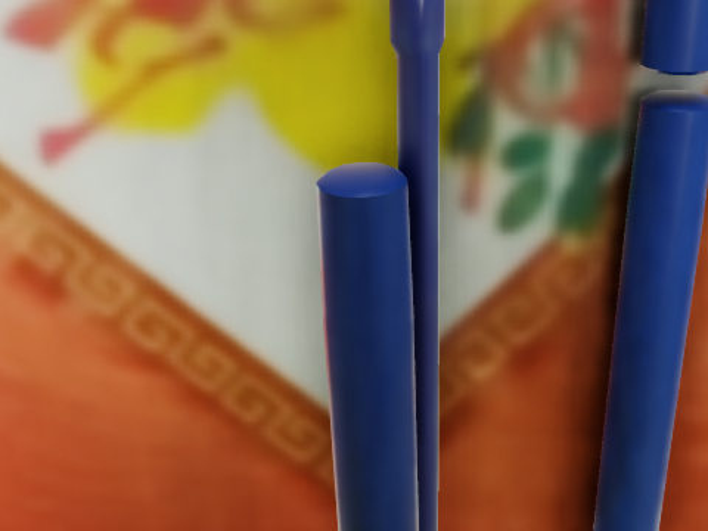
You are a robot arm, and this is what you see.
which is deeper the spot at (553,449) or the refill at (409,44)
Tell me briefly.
The spot at (553,449), by depth.

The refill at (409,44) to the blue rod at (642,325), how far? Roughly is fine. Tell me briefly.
The distance is about 0.04 metres.

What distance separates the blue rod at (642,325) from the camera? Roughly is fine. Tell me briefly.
0.09 metres or so.

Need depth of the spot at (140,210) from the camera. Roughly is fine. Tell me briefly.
The spot at (140,210) sits about 0.09 metres away.

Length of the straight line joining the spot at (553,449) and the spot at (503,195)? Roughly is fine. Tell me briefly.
~0.03 metres

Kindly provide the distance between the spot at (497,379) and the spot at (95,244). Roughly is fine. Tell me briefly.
approx 0.04 metres

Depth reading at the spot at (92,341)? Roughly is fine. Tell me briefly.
Its depth is about 0.10 metres.

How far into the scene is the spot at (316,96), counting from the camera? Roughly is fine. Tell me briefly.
Somewhere near 0.09 metres.

